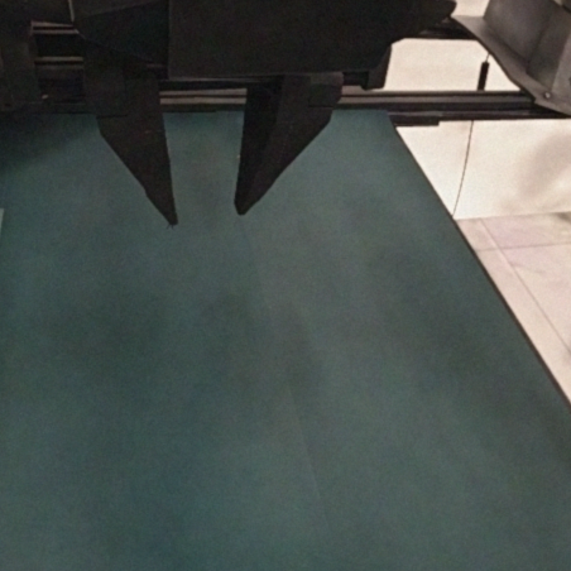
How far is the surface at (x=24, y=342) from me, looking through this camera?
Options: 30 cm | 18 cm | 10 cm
30 cm
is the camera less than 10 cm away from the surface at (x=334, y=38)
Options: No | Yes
No
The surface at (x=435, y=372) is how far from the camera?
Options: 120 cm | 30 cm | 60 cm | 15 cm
30 cm
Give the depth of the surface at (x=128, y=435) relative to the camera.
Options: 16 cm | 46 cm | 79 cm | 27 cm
27 cm
